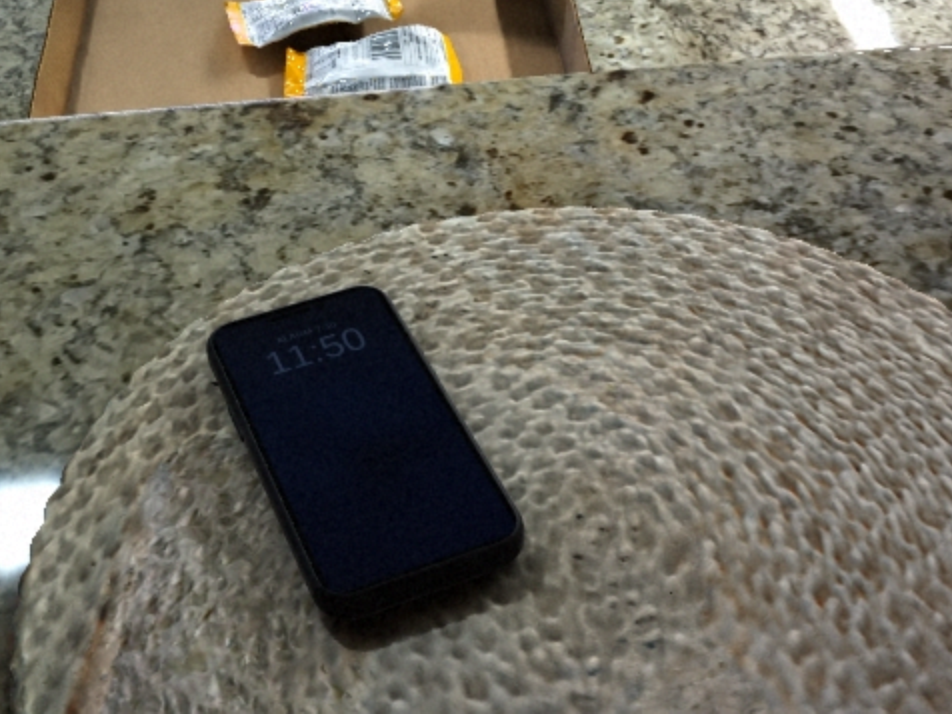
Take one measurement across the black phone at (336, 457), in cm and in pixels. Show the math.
True span ≈ 7.4 cm
Opposite edges: (264, 490), (453, 405)
Span in pixels = √((453 − 264)² + (490 − 405)²) = 207 px
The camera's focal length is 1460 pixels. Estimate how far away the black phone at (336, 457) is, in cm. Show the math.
Distance = focal length × true span / span in pixels = 1460 × 7.4 / 207 = 52.2 cm
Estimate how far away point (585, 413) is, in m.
0.53
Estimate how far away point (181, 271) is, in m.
0.61
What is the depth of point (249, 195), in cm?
64.3
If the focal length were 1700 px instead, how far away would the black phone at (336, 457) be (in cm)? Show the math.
Distance = focal length × true span / span in pixels = 1700 × 7.4 / 207 = 60.8 cm
